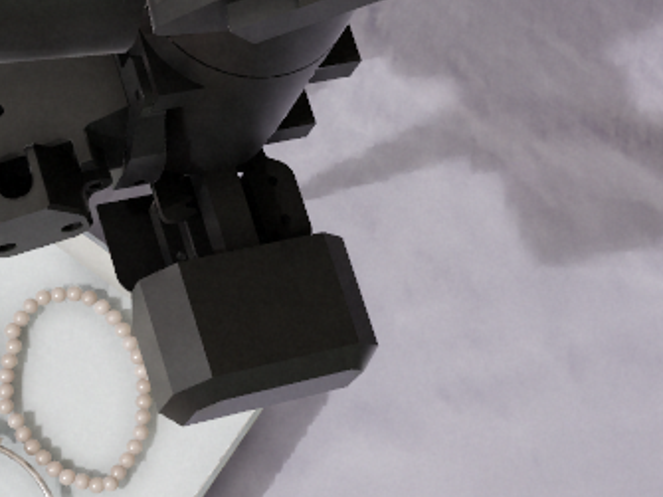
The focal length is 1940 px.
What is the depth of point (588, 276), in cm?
71.8
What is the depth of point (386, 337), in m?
0.703
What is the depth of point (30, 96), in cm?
50.4
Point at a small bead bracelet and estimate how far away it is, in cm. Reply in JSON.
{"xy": [141, 414], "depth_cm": 67.7}
